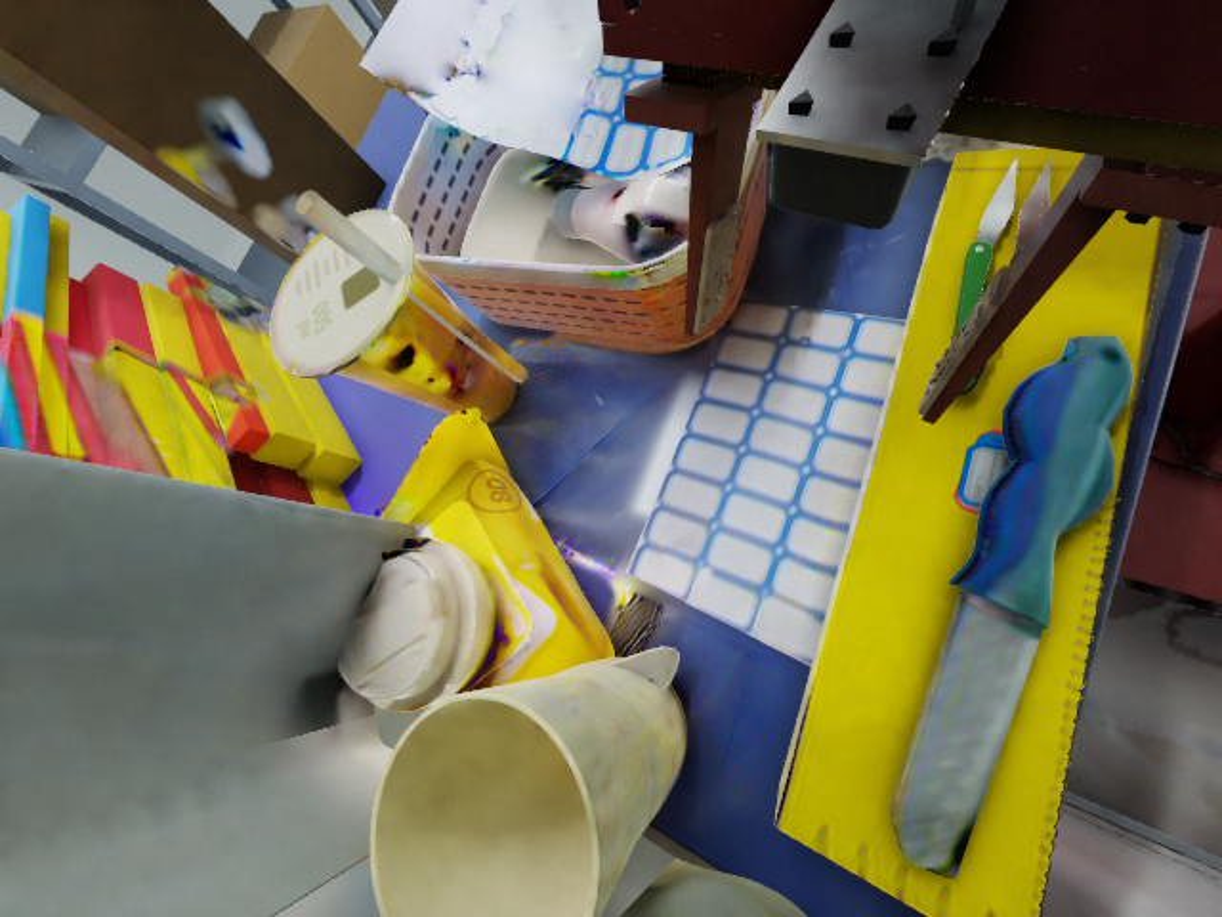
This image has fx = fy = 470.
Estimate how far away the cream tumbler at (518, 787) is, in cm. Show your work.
Real size ≈ 11.6 cm
Edges: (378, 787), (671, 787)
Size in the image = 671 - 378 = 293 px
Distance from the camera = focal length · real size / size in the image = 470 · 11.6 / 293 = 18.6 cm
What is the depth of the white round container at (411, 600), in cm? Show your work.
Real size ≈ 7.1 cm
Edges: (365, 602), (482, 654)
Size in the image = √((482 - 365)² + (654 - 602)²) = 128 px
Distance from the camera = focal length · real size / size in the image = 470 · 7.1 / 128 = 26.1 cm
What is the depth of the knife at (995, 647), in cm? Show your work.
Real size ≈ 20.9 cm
Edges: (926, 870), (1092, 336)
Size in the image = √((1092 - 926)² + (870 - 336)²) = 559 px
Distance from the camera = focal length · real size / size in the image = 470 · 20.9 / 559 = 17.6 cm
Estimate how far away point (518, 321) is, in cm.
34.9
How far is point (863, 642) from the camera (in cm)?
19.6
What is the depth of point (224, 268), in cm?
139.2
